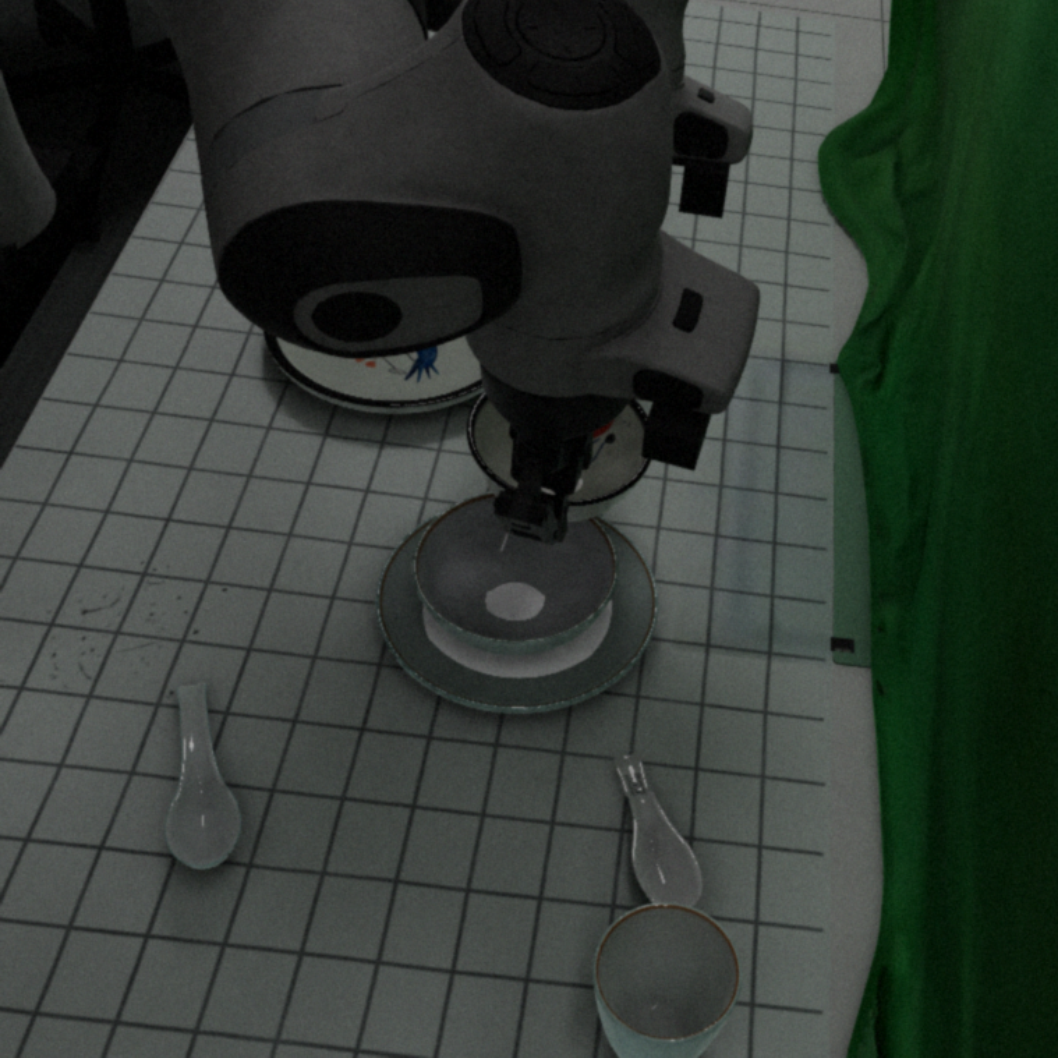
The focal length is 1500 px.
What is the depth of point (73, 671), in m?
0.879
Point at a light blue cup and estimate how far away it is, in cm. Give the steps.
Position in the image: (689, 994)
Endpoints: (592, 979), (741, 979)
Span in pixels = 741 - 592 = 149 px
Real span ≈ 7.1 cm
Depth = focal length * real span / span in pixels = 1500 * 7.1 / 149 = 71.5 cm
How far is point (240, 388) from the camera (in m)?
1.057
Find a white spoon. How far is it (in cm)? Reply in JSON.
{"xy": [655, 852], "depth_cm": 83.7}
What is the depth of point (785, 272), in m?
1.221
